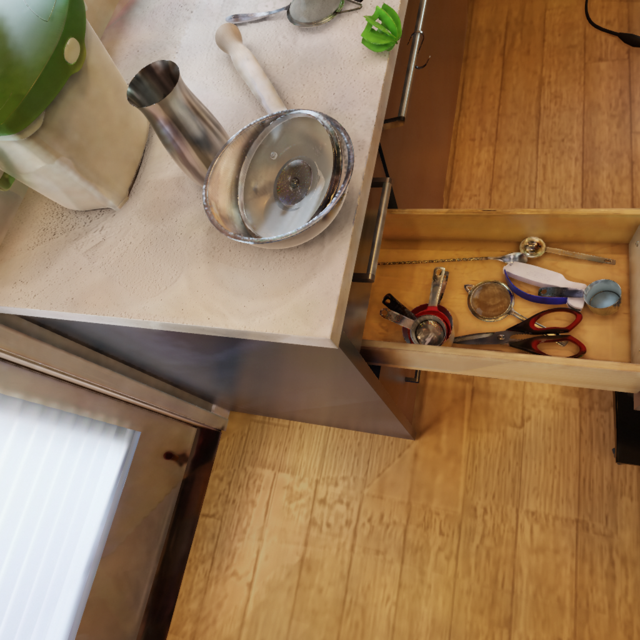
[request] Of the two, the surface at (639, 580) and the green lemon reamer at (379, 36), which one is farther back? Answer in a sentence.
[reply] Between the surface at (639, 580) and the green lemon reamer at (379, 36), the greater distance from the camera belongs to the surface at (639, 580).
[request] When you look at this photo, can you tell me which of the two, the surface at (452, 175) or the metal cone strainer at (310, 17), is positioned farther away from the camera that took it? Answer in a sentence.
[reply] Between the surface at (452, 175) and the metal cone strainer at (310, 17), the greater distance from the camera belongs to the surface at (452, 175).
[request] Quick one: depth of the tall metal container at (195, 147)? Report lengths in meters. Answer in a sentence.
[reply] The scene depth at the tall metal container at (195, 147) is 0.644 m.
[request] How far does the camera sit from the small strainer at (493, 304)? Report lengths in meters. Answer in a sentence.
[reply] The depth of the small strainer at (493, 304) is 0.817 m.
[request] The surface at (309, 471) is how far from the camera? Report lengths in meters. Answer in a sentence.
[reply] Measured from the camera, the surface at (309, 471) is 1.435 m away.
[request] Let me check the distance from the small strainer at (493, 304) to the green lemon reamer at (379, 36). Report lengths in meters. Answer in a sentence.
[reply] As the crow flies, the small strainer at (493, 304) to the green lemon reamer at (379, 36) is 0.455 m.
